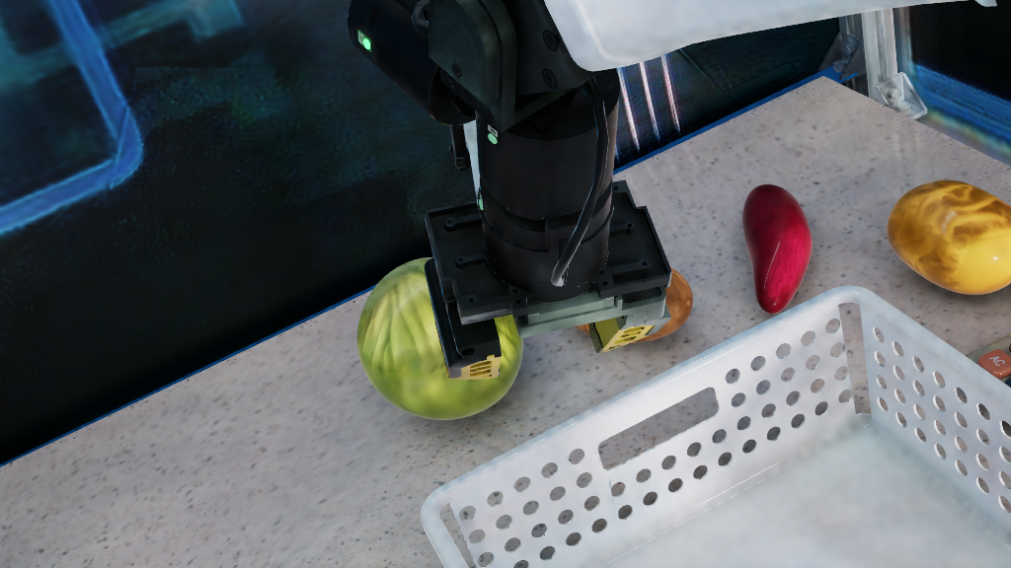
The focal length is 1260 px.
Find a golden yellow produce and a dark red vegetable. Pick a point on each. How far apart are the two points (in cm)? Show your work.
Golden yellow produce: at (928, 236), depth ~ 71.2 cm
Dark red vegetable: at (785, 230), depth ~ 77.0 cm
Difference in the image plane ~ 6.9 cm
Depth difference = 77.0 - 71.2 = 5.8 cm
Distance = sqrt(difference in the image plane**2 + depth difference**2) = sqrt(6.9**2 + 5.8**2) = 9.0 cm
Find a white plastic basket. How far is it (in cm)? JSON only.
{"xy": [875, 514], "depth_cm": 61.6}
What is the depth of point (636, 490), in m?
0.627
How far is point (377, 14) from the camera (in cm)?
52.2
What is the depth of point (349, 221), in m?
0.886
